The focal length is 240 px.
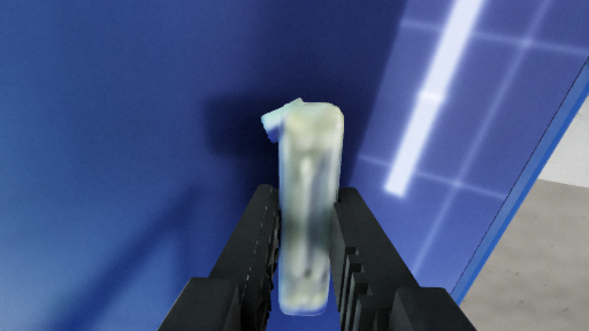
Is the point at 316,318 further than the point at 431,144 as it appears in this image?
Yes

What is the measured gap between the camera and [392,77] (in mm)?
77

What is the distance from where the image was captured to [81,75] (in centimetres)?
7.8

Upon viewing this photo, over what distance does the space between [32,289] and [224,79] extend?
13.4 centimetres

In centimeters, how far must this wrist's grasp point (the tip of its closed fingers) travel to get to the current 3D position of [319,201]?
1.2

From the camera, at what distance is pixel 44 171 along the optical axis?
3.56 inches

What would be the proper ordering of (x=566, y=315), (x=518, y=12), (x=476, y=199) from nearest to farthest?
(x=518, y=12) → (x=476, y=199) → (x=566, y=315)

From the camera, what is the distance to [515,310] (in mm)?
1122

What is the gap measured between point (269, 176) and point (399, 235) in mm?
58

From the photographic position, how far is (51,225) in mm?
99

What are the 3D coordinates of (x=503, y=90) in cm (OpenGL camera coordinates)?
(6.8, 2.4, -7.7)

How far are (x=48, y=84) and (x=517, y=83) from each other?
153mm

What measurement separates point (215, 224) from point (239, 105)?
0.049 m

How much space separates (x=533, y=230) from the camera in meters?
0.972

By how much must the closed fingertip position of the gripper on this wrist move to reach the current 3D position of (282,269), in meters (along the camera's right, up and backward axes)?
(-0.007, -0.015, 0.004)

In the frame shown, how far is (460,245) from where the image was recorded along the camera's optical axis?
0.322 ft

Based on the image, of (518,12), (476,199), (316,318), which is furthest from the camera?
(316,318)

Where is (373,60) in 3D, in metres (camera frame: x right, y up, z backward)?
(0.025, 0.033, -0.075)

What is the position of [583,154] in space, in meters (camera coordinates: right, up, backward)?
(0.646, 0.024, -0.534)

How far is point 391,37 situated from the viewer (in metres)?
0.073

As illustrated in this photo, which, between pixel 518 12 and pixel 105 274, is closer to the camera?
pixel 518 12

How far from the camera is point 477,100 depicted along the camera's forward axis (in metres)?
0.079

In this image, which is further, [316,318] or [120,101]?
[316,318]

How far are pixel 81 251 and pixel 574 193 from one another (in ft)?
4.657

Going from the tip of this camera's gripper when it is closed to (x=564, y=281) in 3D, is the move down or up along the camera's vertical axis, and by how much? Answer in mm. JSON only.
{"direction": "down", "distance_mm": 498}

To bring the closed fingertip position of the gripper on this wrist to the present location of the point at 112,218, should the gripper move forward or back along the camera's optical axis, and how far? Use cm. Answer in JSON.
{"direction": "forward", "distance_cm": 2.9}
